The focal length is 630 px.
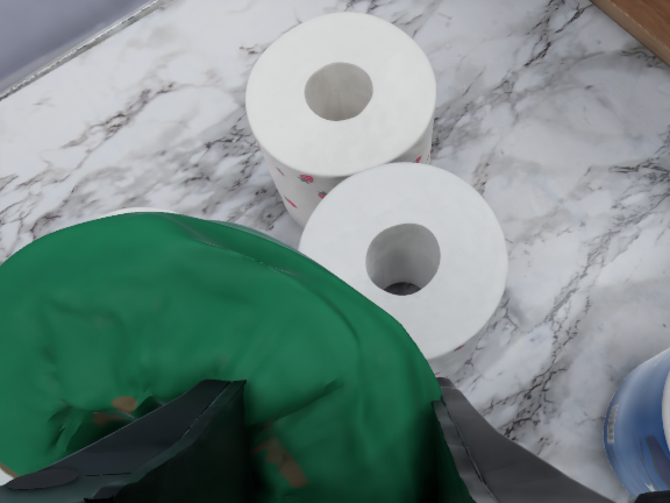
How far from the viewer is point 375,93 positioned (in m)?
0.37

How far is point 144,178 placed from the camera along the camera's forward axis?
1.621 ft

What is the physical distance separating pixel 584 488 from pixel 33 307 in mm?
105

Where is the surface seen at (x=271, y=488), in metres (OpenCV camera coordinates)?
(-0.011, 0.043, 0.115)

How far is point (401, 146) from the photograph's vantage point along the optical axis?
0.35 m

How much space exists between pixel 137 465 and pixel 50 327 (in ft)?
0.18

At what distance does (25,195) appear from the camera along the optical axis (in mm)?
500

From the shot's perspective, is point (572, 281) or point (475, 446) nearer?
point (475, 446)

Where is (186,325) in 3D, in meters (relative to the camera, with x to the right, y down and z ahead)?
(-0.028, 0.014, 0.121)

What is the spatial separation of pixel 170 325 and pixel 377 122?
261 millimetres

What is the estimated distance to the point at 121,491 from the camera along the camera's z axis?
0.216ft

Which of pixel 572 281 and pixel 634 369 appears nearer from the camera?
pixel 634 369

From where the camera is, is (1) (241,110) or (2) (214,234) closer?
(2) (214,234)

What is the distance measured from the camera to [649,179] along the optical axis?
452 mm

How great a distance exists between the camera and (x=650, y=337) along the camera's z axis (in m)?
0.41

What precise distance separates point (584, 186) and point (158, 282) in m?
0.40

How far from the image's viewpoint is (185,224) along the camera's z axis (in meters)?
0.14
